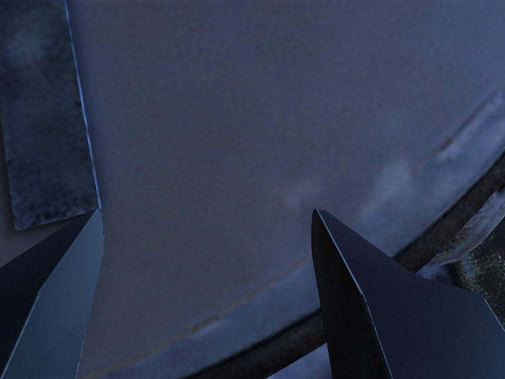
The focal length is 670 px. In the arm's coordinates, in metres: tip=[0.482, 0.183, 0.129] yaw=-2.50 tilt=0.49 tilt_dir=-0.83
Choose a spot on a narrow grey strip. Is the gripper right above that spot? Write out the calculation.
Narrow grey strip: pixel (57, 187)
Where the gripper would land: (224, 224)
Error right in the picture ≈ -0.038 m
Error up in the picture ≈ 0.008 m
Picture right, in the arm's axes = (cos(yaw), sin(yaw)) = (cos(-2.50), sin(-2.50)) = (-0.801, -0.598)
Picture up, in the arm's axes = (-sin(yaw), cos(yaw)) = (0.598, -0.801)
Move = error right × picture right + error up × picture up = -0.038 × (-0.801, -0.598) + 0.008 × (0.598, -0.801) = (0.035, 0.016) m
New position = tip + move = (0.482, 0.183) + (0.035, 0.016) = (0.517, 0.199) m
Length of the move = √(0.035² + 0.016²) = 0.038 m
Lined up (within 0.02 m)? 0.038 ≥ 0.02, so no
